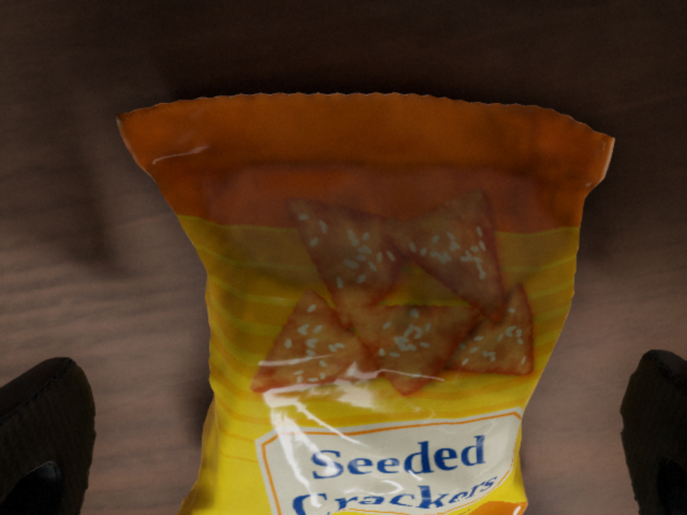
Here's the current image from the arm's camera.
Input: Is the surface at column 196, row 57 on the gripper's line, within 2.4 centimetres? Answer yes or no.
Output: No
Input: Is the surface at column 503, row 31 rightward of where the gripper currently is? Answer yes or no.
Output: Yes
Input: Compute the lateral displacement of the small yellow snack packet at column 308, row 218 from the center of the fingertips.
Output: Left 0.7 centimetres
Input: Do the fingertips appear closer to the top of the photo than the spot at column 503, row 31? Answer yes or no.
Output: No
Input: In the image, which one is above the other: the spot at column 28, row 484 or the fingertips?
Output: The fingertips
